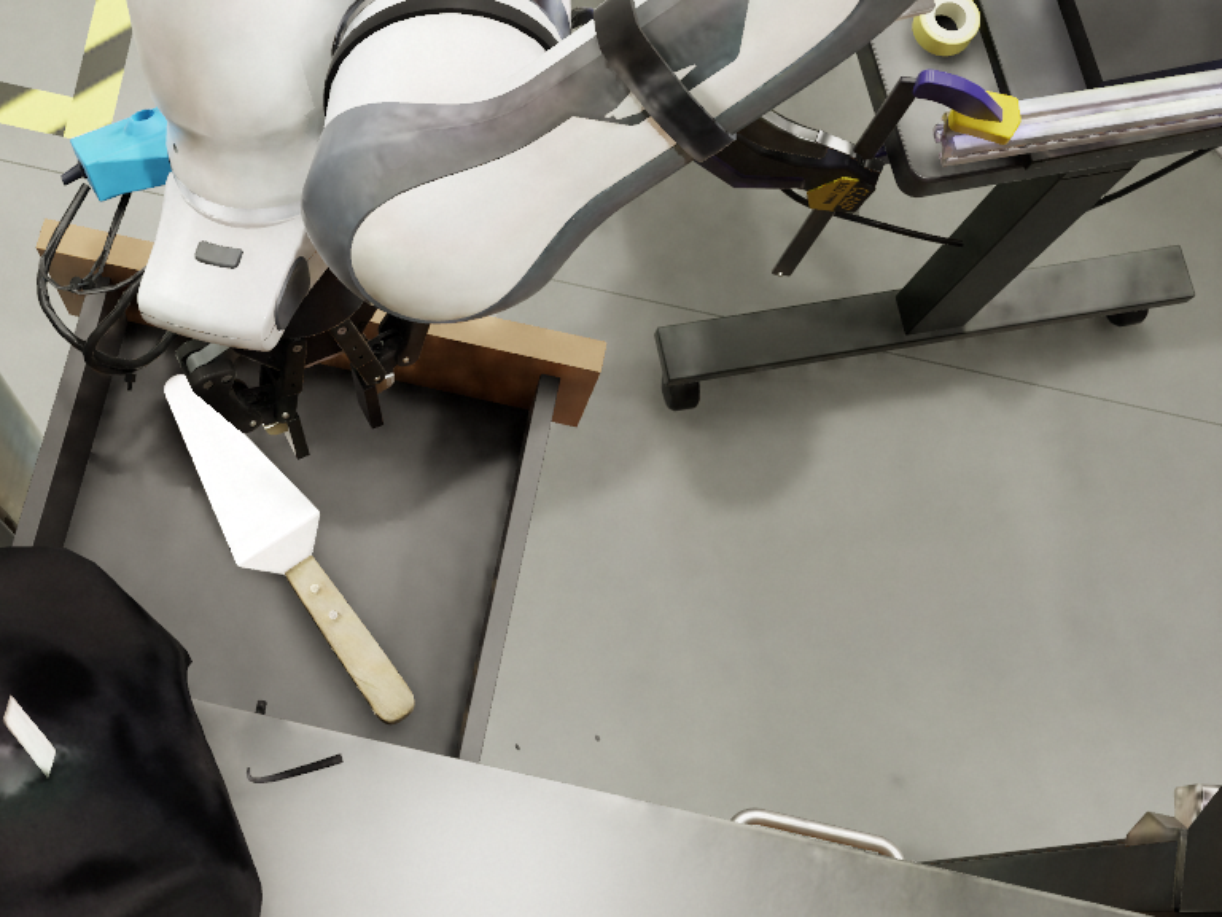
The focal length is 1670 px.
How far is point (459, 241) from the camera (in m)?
0.600
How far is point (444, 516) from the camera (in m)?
1.047
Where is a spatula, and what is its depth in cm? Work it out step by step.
Location: (241, 503)
Opposite edges: (263, 571), (319, 519)
Apparent span = sqrt((319 - 263)^2 + (571 - 519)^2) = 76 px
Actual span ≈ 4.8 cm
Depth = focal length * actual span / apparent span = 1670 * 4.8 / 76 = 105.5 cm
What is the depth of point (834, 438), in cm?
182.2
